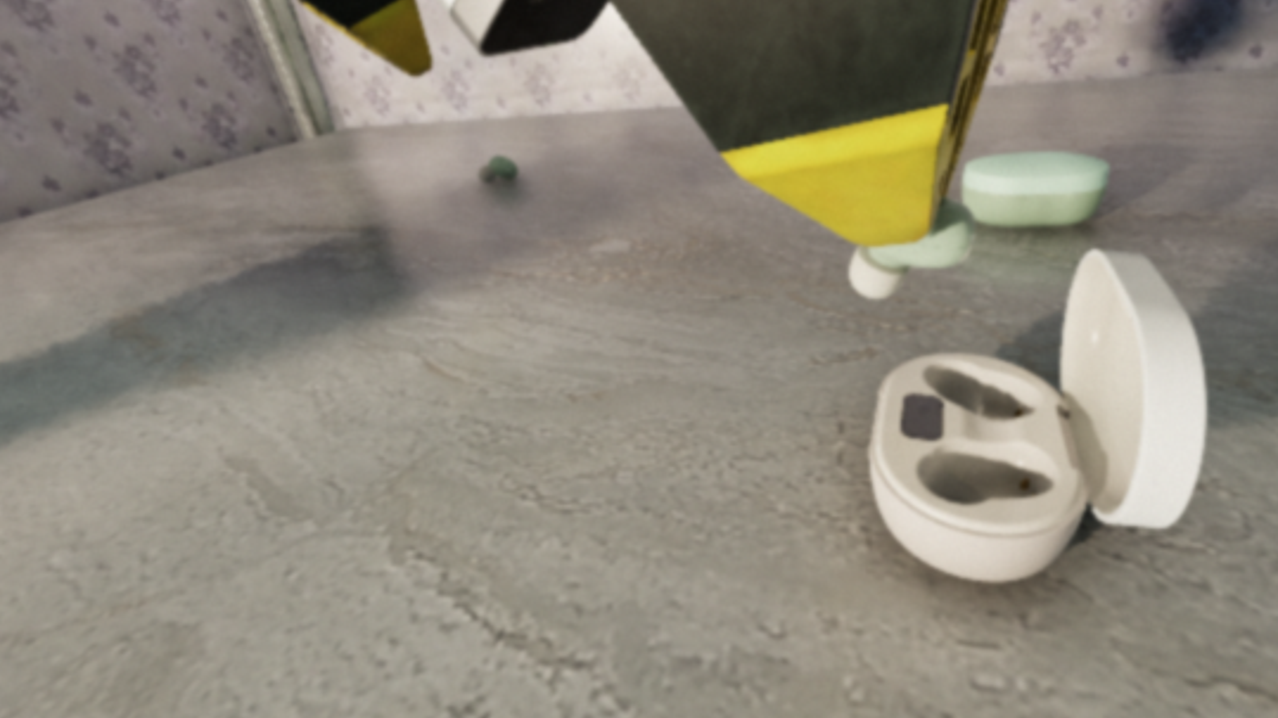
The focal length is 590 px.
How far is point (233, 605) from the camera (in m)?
0.12
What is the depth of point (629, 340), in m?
0.21
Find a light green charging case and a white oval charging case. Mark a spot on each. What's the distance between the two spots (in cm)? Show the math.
Light green charging case: at (1058, 190), depth ≈ 25.2 cm
White oval charging case: at (956, 477), depth ≈ 12.2 cm
Difference in the image plane ≈ 12.8 cm
Depth difference = 25.2 - 12.2 = 13.0 cm
Total distance = √(difference in the image plane² + depth difference²) = √(12.8² + 13.0²) = 18.2 cm
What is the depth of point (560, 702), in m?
0.10
